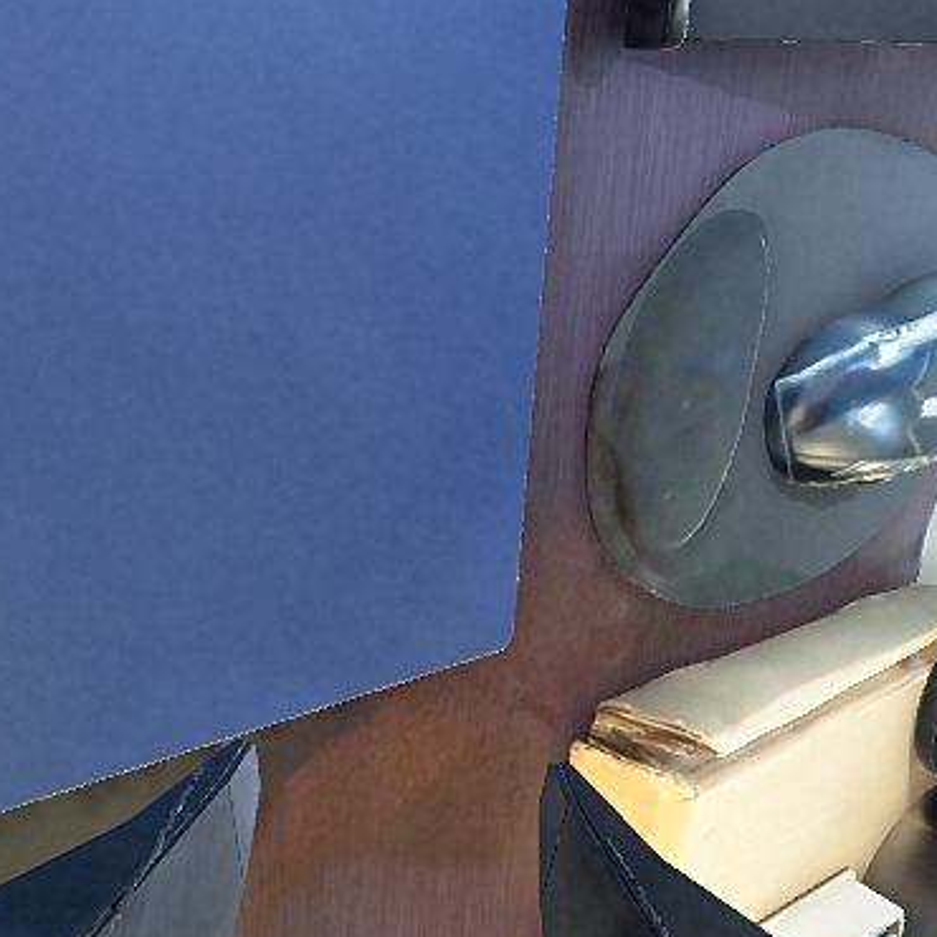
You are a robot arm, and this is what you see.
nearer jaws the computer mouse @ <925, 365> vs the spot at <51, 705> = spot at <51, 705>
claw tip to the spot at <791, 287> distance (cm) = 29
